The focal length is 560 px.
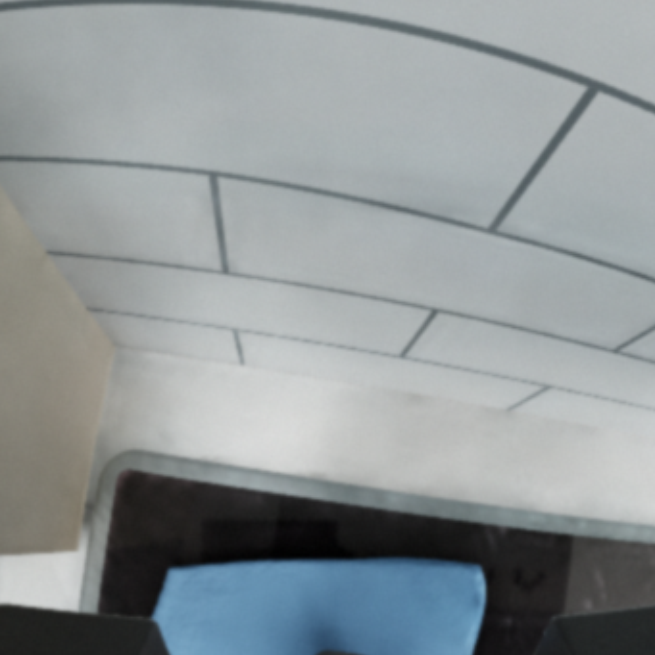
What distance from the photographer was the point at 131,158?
9.0cm

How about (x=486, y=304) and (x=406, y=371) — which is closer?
(x=486, y=304)

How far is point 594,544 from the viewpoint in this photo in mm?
182

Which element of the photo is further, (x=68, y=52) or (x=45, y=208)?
(x=45, y=208)

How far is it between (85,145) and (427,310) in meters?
0.08

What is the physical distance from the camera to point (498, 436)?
0.646 feet

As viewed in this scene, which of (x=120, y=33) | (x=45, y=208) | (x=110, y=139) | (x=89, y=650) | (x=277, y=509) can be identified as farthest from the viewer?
(x=277, y=509)

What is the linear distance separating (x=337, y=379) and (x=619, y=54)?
0.15 m

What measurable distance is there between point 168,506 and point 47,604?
58 millimetres

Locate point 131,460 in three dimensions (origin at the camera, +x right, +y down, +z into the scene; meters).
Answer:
(-0.066, 0.043, 0.177)

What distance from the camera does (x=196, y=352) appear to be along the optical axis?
189mm

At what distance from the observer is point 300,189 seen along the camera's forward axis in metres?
0.09

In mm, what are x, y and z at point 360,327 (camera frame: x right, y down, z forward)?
(9, 0, 149)

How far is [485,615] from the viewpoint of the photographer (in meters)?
0.17

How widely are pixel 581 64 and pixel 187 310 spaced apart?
0.394 ft

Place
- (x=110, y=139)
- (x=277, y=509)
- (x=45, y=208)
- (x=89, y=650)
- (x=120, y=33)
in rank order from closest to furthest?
(x=89, y=650) → (x=120, y=33) → (x=110, y=139) → (x=45, y=208) → (x=277, y=509)

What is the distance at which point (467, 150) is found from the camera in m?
0.08

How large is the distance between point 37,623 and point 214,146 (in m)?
0.07

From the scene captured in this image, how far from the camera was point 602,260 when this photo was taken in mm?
97

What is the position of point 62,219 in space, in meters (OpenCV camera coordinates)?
(-0.056, -0.025, 0.111)

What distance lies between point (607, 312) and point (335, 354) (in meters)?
0.08

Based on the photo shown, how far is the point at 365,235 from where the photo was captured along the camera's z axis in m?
0.11

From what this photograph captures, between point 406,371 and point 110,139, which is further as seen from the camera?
point 406,371
